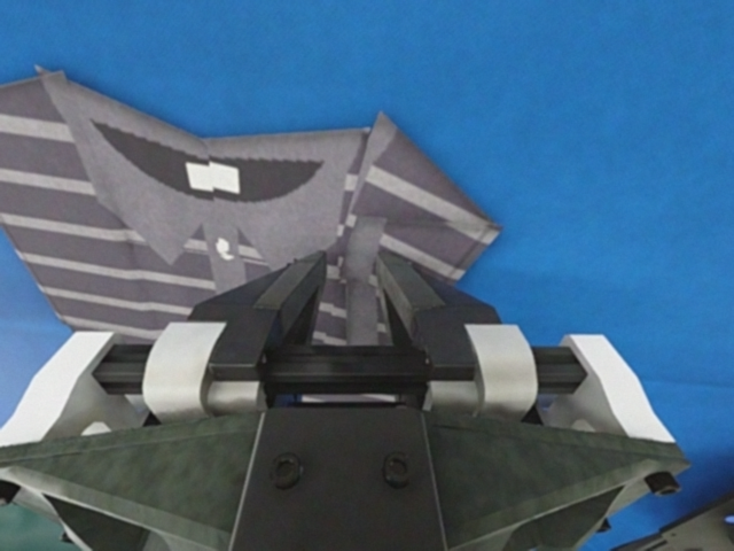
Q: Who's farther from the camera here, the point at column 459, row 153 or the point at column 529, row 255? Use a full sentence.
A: Between the point at column 529, row 255 and the point at column 459, row 153, the one that lies farther from the camera is the point at column 529, row 255.
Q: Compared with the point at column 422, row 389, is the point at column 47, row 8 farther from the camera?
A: Yep.
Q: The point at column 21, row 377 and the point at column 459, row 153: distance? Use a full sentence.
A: The direct distance between the point at column 21, row 377 and the point at column 459, row 153 works out to 17 inches.
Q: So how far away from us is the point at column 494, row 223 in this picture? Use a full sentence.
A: Along the camera's viewing axis, the point at column 494, row 223 is 6 inches out.
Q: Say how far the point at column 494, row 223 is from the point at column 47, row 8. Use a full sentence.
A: In the real scene, the point at column 494, row 223 and the point at column 47, row 8 are separated by 8 inches, point to point.
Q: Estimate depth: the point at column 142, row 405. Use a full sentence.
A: The photo places the point at column 142, row 405 at a depth of 4 inches.
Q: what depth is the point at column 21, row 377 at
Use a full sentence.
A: The depth at the point at column 21, row 377 is 12 inches.
